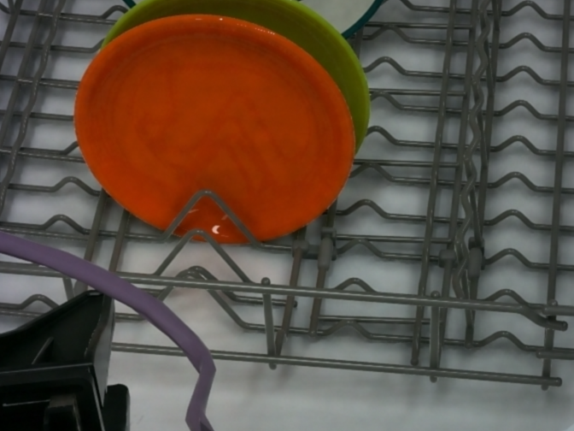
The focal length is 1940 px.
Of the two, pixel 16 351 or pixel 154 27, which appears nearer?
pixel 16 351

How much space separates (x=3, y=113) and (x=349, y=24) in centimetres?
21.3

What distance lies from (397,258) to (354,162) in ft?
0.24

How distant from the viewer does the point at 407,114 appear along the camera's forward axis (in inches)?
45.81

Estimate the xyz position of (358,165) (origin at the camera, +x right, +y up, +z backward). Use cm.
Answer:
(4.2, 2.9, -113.6)

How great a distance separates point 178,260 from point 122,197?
47 mm

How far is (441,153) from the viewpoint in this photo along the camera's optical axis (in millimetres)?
1126

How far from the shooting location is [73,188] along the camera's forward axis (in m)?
1.13

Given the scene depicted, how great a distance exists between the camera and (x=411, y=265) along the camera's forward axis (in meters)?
1.08

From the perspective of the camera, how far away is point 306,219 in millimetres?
1076

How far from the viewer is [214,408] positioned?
3.346 ft

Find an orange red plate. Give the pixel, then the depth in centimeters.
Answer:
[257, 137], 106.3 centimeters

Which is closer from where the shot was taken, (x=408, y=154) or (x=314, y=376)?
(x=314, y=376)

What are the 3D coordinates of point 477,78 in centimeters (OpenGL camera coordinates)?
(10.7, 7.7, -108.4)

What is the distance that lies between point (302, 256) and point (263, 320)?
4.8cm

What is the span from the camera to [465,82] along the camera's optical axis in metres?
1.17

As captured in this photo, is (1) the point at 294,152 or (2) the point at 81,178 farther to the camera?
(2) the point at 81,178

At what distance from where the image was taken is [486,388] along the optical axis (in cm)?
102.2
